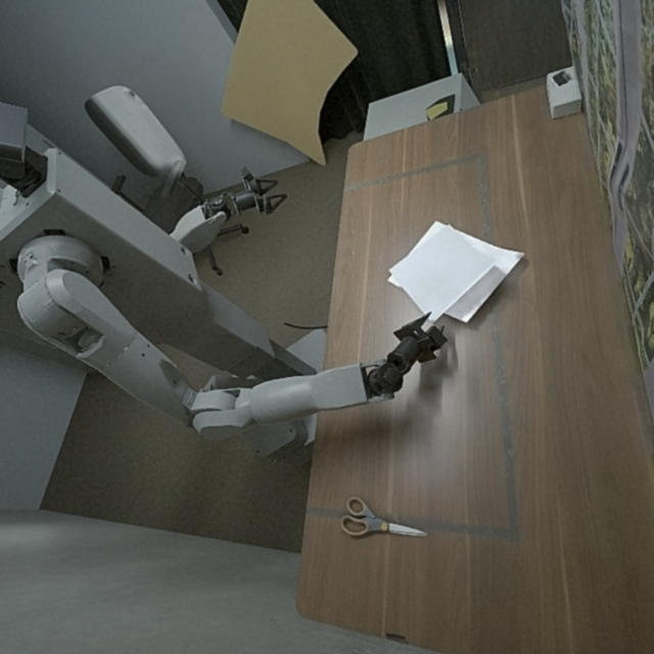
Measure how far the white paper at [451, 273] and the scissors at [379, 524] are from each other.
My estimate is 664mm.

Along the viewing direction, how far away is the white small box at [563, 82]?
I'd say 1139mm.

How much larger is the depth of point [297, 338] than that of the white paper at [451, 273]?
That's about 1263mm.

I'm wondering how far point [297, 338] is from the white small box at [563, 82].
~1671mm

